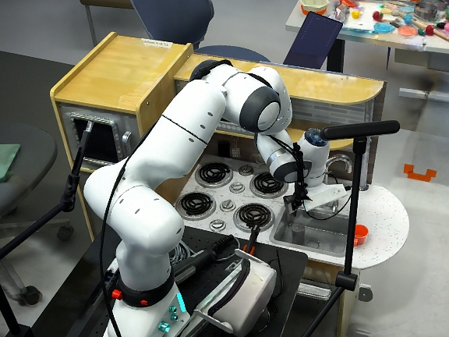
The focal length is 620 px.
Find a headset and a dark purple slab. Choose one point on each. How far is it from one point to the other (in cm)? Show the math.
Headset: pixel (259, 286), depth: about 141.5 cm
Dark purple slab: pixel (311, 51), depth: about 220.3 cm
Difference across the image: about 71.0 cm
Depth difference = 220.3 - 141.5 = 78.8 cm
Distance = sqrt(difference across the image^2 + depth difference^2) = sqrt(71.0^2 + 78.8^2) = 106.1 cm
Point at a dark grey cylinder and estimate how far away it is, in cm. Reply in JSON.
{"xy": [298, 237], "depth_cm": 198.2}
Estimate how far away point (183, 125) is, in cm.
121.4
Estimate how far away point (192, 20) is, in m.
3.00
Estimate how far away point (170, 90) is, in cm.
187.2
